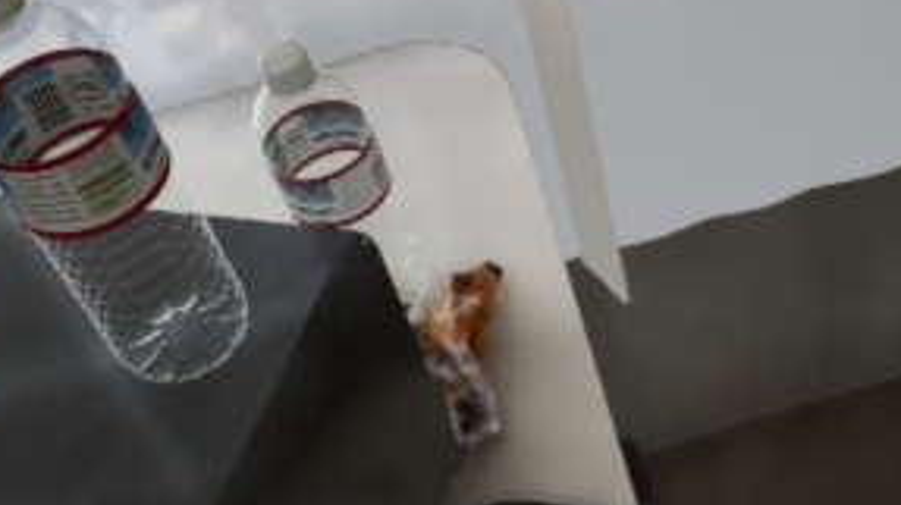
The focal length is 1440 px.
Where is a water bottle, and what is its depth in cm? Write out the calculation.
Position in the image: (80, 111)
Opposite edges: (28, 231), (168, 147)
Apparent size = √((168 − 28)² + (231 − 147)²) = 163 px
Real size ≈ 6.3 cm
Distance from the camera = focal length × real size ÷ apparent size = 1440 × 6.3 ÷ 163 = 55.7 cm
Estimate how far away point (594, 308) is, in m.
1.520
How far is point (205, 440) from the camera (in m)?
0.617
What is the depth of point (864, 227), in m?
1.527
